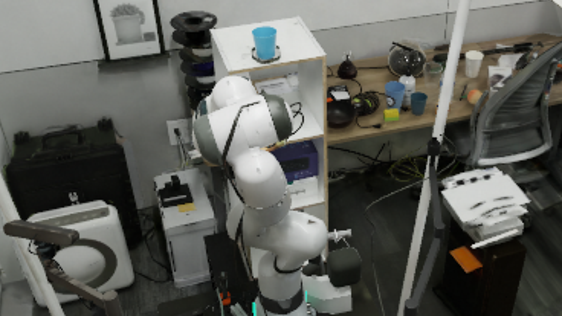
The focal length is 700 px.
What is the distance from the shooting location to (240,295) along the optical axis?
2070 millimetres

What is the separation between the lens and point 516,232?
265.3 centimetres

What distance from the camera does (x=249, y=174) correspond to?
1493 millimetres

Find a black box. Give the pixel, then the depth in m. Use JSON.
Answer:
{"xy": [475, 296], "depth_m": 2.929}

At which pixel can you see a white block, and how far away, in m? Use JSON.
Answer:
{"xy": [495, 214], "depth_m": 2.669}

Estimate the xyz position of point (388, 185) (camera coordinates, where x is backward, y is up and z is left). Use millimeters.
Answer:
(-3836, -152, -595)

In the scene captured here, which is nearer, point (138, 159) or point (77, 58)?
point (77, 58)

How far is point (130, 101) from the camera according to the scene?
3.390 m

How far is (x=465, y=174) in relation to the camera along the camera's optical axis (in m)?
2.881

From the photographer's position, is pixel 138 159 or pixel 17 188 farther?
pixel 138 159

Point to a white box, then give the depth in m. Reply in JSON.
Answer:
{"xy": [184, 248], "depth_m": 3.215}

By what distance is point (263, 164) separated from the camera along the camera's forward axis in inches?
58.94

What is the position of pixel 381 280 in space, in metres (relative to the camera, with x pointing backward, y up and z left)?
(-3.289, -0.575, -0.472)

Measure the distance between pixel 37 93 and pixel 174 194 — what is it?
2.489 ft

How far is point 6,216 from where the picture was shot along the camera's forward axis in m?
1.966

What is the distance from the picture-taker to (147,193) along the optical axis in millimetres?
3728

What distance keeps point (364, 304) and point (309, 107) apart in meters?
0.768

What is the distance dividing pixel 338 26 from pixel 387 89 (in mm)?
499

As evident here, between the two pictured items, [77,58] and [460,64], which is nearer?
[77,58]

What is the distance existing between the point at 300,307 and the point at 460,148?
1640 millimetres
